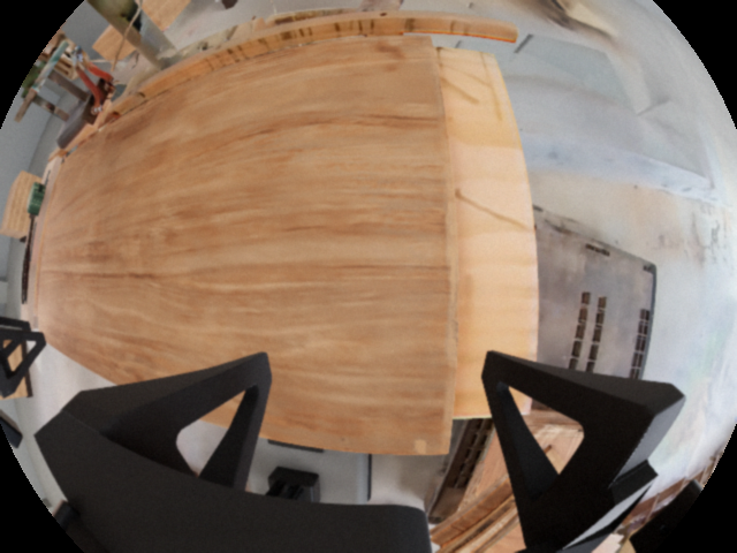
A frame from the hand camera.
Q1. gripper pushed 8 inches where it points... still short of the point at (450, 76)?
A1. nope

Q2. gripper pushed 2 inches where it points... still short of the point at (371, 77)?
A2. yep

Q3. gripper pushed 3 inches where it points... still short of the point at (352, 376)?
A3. nope

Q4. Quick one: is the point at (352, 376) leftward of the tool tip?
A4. yep

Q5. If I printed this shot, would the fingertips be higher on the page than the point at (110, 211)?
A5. nope

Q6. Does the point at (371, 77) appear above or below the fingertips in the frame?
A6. above

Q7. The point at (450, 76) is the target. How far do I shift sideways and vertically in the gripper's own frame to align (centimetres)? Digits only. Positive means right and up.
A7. [6.7, 17.7]

